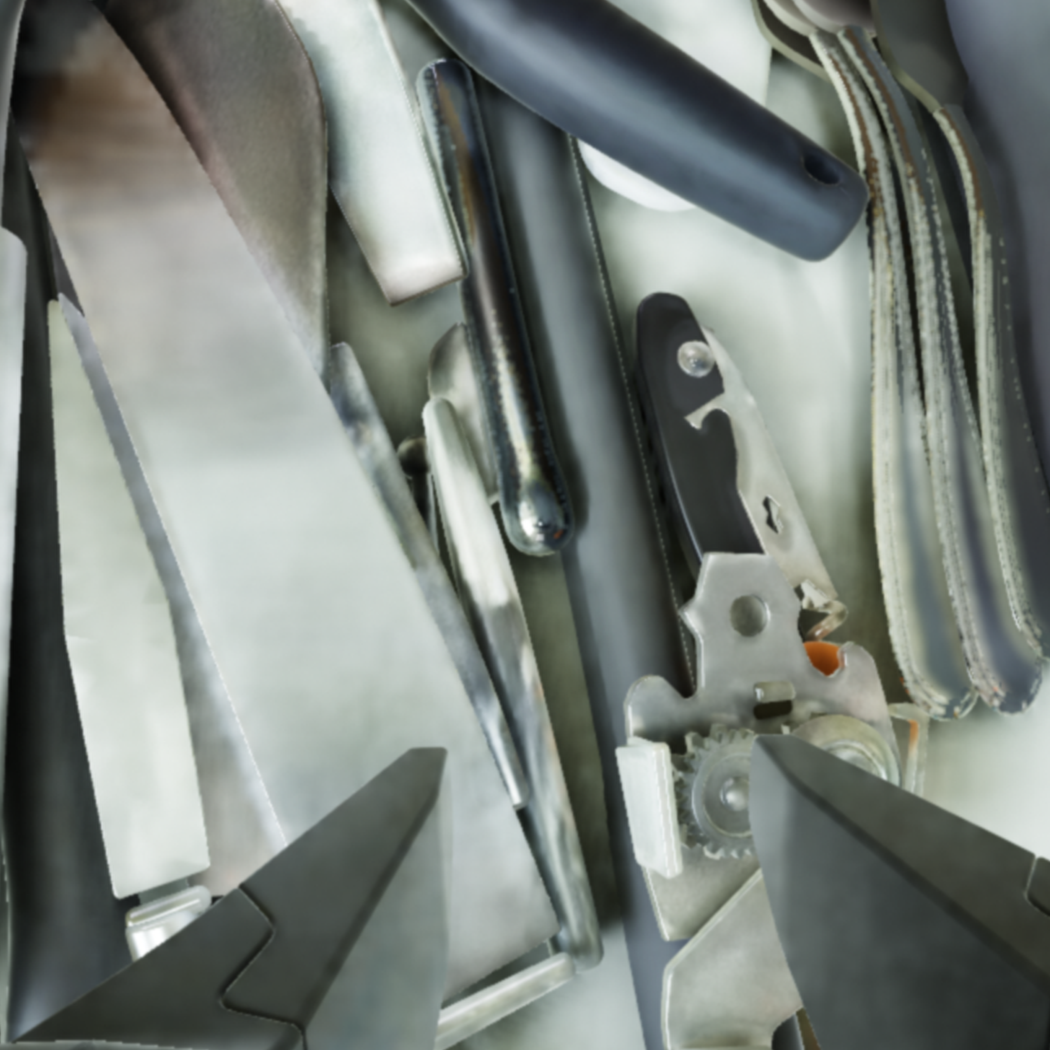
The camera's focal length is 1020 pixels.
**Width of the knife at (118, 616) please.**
0.6 in.

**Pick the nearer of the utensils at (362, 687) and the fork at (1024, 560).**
The utensils.

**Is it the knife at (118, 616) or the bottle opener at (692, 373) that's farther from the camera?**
The bottle opener.

